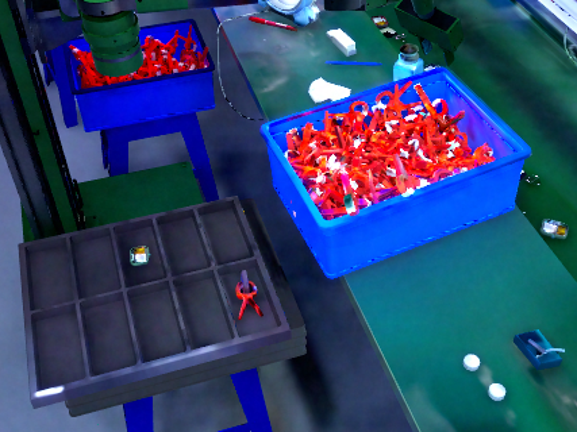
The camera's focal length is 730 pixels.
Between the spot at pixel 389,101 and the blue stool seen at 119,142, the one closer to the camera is the spot at pixel 389,101.
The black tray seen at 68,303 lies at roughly 1.47 m from the camera.
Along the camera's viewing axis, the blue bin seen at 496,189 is 1.33 m out.
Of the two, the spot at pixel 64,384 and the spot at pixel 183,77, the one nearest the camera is the spot at pixel 64,384.
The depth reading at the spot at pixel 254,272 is 1.55 m.
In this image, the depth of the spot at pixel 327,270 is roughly 1.31 m.
